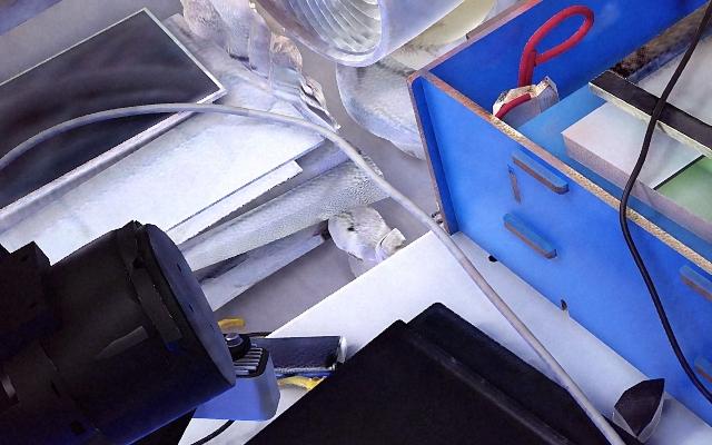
is the point at (517,293) closer than 18 inches to the camera
No.
Which object, the point at (250,241) or the point at (586,155), has more distance to the camera?
point at (250,241)
Roughly how far is the point at (179,37) from the point at (645,127) in the actual scene in inches? Digits only.
17.5
How far does the camera sit from the point at (645,127) in inches? Digits only.
35.6
Estimate the extra distance from the camera to the point at (179,37) compared with the point at (455,256). Use inches. Digits only.
9.7
